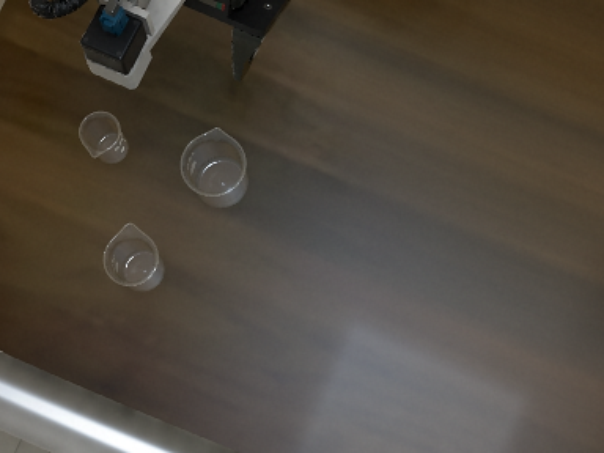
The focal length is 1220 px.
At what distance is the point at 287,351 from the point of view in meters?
1.13

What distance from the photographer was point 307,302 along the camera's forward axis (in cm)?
113.7

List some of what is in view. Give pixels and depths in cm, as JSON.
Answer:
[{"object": "small clear glass beaker", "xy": [123, 254], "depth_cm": 113.1}, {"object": "smallest clear glass beaker", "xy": [101, 132], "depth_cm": 116.7}]

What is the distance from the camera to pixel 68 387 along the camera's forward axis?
0.27 m

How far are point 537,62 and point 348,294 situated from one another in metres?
0.29

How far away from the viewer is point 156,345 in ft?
3.73

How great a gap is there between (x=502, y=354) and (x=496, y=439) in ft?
0.25

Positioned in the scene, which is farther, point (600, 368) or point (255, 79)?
point (255, 79)

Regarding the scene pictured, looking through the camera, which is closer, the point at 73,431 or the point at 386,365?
the point at 73,431

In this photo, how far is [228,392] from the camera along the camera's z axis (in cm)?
112.3

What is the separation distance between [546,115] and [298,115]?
0.24 metres

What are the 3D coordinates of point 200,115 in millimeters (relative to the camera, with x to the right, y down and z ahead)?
(-98, -107, 1179)

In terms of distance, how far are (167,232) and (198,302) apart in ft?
0.24

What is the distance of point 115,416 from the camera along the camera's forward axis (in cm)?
27.0

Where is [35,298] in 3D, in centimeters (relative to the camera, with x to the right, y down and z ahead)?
(-25.1, 6.7, 115.0)

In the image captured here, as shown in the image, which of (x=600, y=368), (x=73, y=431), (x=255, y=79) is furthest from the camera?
(x=255, y=79)

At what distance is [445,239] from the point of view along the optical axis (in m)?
1.14

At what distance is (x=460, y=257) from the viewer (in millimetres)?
1139
